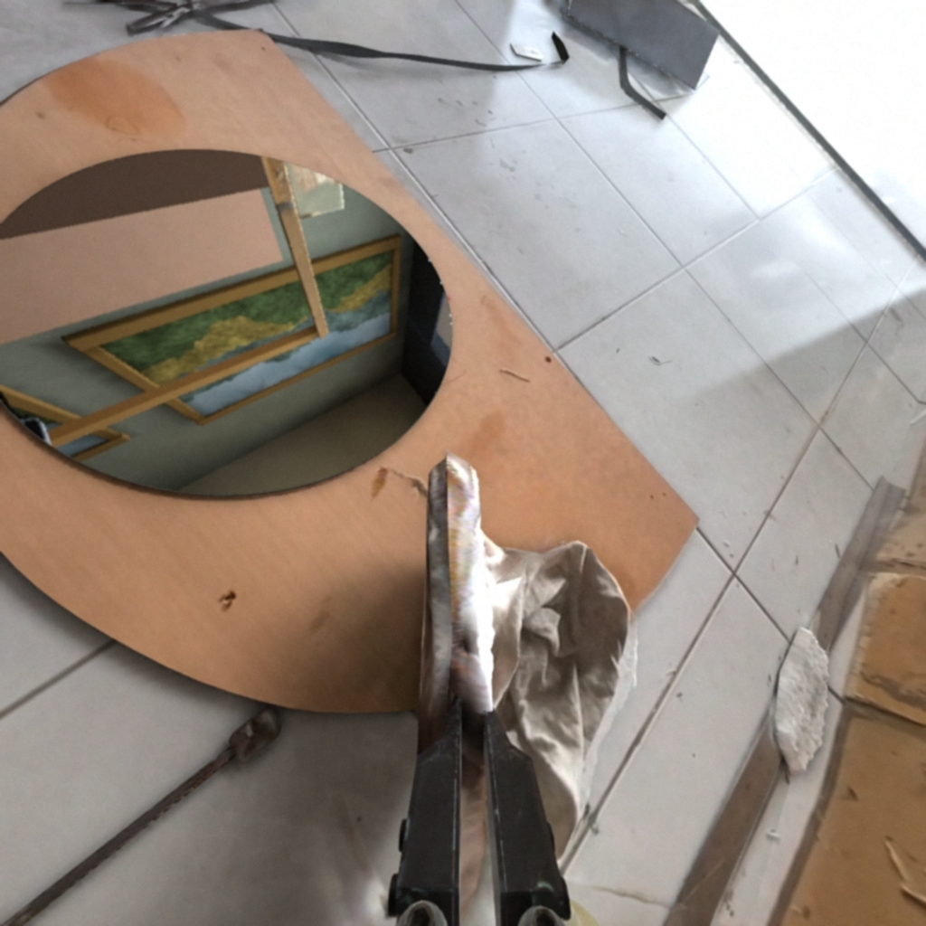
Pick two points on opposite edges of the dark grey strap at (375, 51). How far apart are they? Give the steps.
Physical span ≈ 35.0 cm
Opposite edges: (287, 42), (525, 69)
Span in pixels = √((525 - 287)² + (69 - 42)²) = 240 px
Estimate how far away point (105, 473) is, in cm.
17.4
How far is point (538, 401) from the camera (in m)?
0.278
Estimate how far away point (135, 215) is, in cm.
21.9
